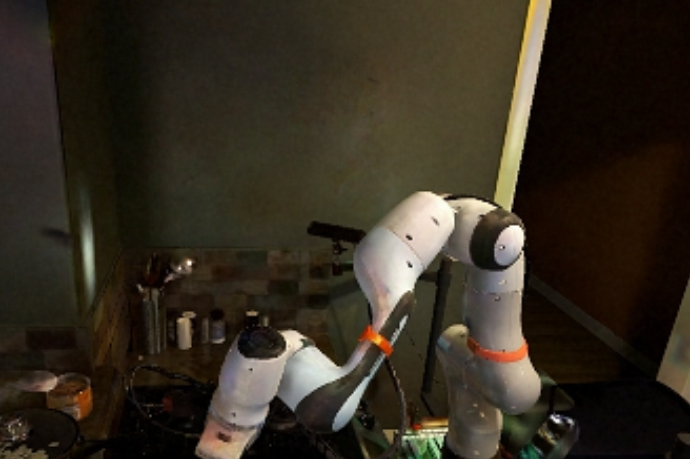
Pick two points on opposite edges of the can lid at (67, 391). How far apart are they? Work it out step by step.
Actual span ≈ 14.2 cm
Endpoints: (27, 373), (92, 403)
Span in pixels = √((92 − 27)² + (403 − 373)²) = 72 px
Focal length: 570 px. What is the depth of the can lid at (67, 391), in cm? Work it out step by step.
Distance = focal length × actual span / span in pixels = 570 × 14.2 / 72 = 112.4 cm
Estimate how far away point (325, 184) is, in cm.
171.7
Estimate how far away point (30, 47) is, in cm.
101.6
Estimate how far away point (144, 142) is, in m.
1.593
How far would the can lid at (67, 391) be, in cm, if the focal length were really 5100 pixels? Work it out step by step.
Distance = focal length × actual span / span in pixels = 5100 × 14.2 / 72 = 1005.8 cm
